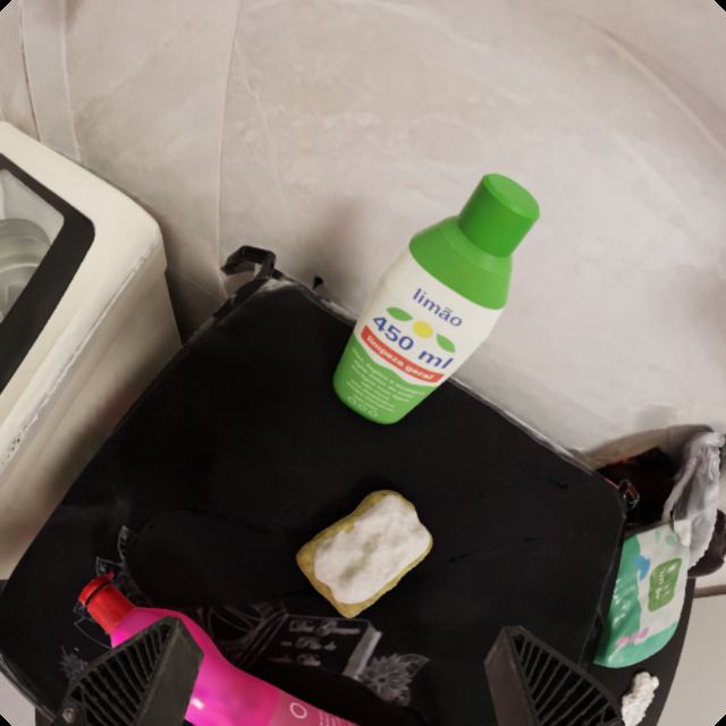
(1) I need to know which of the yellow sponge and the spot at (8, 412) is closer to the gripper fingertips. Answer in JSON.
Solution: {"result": "yellow sponge"}
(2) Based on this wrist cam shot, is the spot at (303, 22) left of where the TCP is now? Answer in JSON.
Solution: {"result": true}
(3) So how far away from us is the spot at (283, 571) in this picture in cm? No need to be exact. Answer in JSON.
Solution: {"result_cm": 22}
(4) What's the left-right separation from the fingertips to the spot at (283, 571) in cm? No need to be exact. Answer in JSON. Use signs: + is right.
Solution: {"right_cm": -6}
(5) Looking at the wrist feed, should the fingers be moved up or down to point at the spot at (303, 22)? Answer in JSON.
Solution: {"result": "up"}
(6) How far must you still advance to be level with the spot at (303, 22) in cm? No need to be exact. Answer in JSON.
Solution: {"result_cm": 21}
